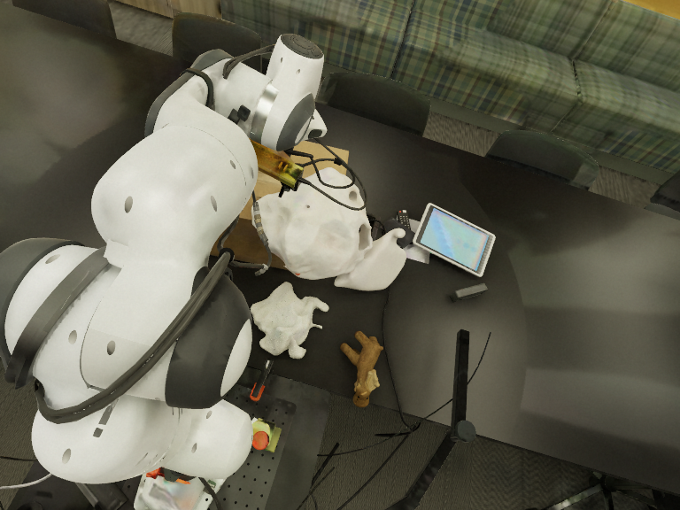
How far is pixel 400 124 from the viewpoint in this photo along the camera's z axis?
194.4 cm

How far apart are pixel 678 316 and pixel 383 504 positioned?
144.0 cm

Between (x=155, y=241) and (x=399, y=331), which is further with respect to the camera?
(x=399, y=331)

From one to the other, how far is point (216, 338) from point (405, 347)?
1070mm

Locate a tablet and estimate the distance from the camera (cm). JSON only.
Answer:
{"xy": [449, 243], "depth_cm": 147.4}

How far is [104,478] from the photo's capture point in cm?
34.0

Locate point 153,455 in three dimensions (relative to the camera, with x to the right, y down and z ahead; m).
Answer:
(-0.181, 0.194, 0.381)

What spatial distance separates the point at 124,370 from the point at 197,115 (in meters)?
0.250

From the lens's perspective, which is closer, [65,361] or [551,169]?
[65,361]

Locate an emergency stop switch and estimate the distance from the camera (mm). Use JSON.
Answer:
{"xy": [263, 430], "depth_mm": 863}

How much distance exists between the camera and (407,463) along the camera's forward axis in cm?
179.7

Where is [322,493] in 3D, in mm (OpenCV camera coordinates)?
(-74, 1018, 1675)

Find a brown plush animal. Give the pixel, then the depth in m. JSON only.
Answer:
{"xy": [367, 351], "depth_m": 1.185}

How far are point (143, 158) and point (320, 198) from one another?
0.792m

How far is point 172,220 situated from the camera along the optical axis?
304 millimetres

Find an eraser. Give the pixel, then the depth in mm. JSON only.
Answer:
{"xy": [483, 288], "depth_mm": 1407}

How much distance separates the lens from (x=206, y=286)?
0.953 ft

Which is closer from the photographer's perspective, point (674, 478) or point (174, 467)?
point (174, 467)

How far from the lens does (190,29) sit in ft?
6.146

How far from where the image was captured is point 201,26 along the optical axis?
6.126 feet

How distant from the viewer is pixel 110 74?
1.664 meters
